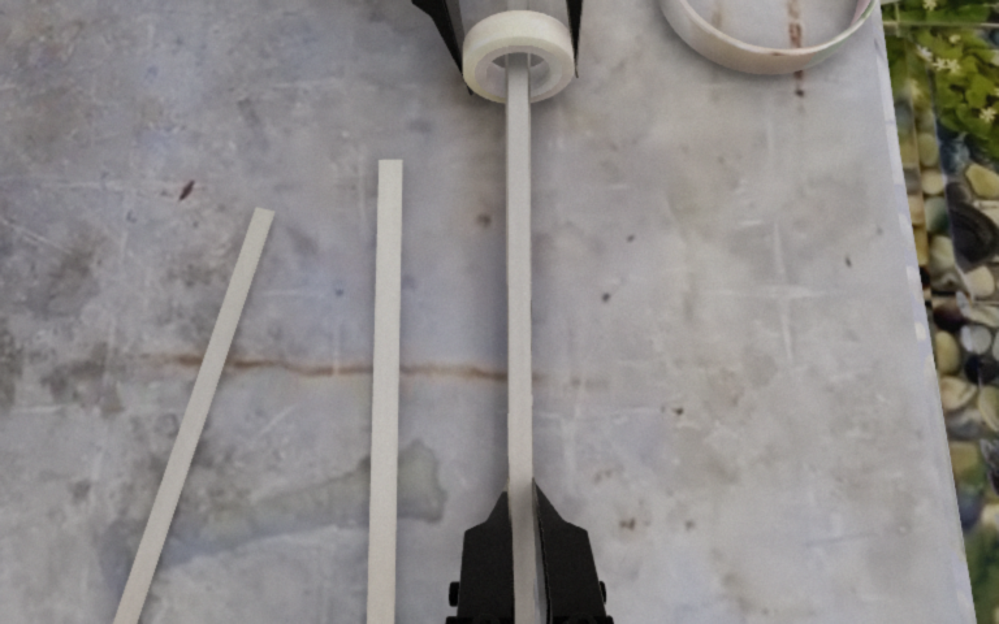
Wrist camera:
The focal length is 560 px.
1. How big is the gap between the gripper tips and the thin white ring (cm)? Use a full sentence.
The distance from the fingertips to the thin white ring is 18.4cm.
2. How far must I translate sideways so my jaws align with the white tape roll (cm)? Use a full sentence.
Relative to the jaws, the side-to-side position of the white tape roll is 1.3cm to the right.
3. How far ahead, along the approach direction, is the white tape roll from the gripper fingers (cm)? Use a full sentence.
In the pointing direction, the distance still to close between the jaws and the white tape roll is 5.4cm.
